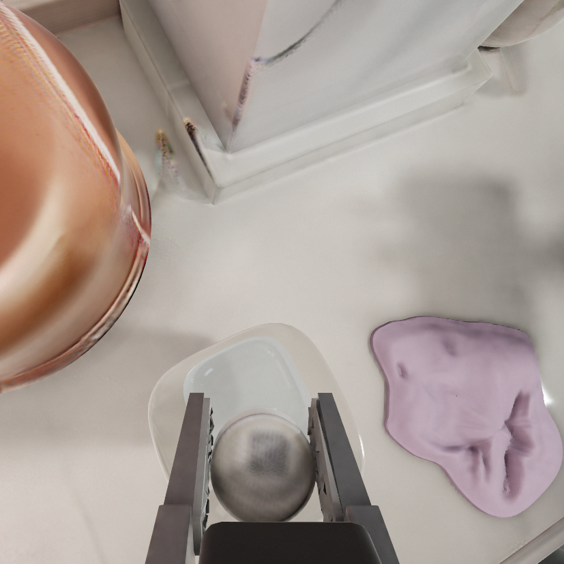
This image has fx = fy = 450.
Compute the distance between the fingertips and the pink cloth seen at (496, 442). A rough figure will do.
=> 34 cm
